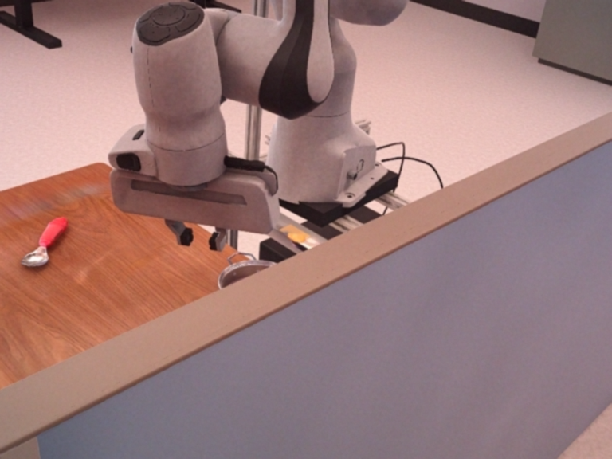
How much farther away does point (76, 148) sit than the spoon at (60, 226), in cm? Looks like 164.2 cm.
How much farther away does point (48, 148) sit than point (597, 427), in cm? Looks like 96.3 cm.
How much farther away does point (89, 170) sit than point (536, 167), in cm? Looks like 37.6 cm.
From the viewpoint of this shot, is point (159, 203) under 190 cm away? yes
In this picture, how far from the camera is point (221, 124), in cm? I'd say 78.2 cm.
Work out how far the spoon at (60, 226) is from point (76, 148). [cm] Estimated: 174.1 cm.
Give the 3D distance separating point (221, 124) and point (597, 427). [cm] My estimate is 132.2 cm.
